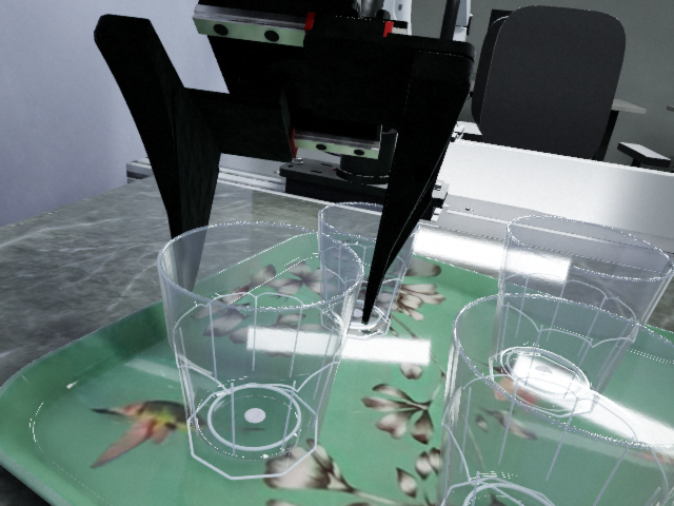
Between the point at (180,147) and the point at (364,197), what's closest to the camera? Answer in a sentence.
The closer one is the point at (180,147).
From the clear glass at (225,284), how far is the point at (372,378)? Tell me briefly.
Straight line: 10.3 centimeters.
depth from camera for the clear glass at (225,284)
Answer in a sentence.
It's roughly 24.3 centimeters from the lens.
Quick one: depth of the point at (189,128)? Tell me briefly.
Close to 22.3 centimeters.
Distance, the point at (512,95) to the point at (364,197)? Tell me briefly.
About 154.3 centimeters apart.
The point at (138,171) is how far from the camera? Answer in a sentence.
I'd estimate 65.2 centimeters.
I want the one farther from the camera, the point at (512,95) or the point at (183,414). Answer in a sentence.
That would be the point at (512,95).
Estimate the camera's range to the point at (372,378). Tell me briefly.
Roughly 28.7 centimeters from the viewpoint.
